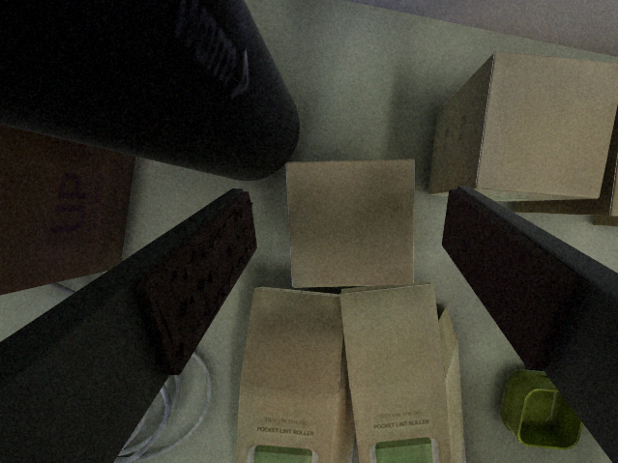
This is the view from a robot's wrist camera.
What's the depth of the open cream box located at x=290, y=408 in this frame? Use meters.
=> 0.15m.
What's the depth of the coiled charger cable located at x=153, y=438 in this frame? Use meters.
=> 0.20m.
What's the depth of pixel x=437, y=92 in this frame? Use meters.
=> 0.17m.
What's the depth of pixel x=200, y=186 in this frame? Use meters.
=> 0.20m.
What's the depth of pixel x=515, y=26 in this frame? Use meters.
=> 0.16m.
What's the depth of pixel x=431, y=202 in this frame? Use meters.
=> 0.18m.
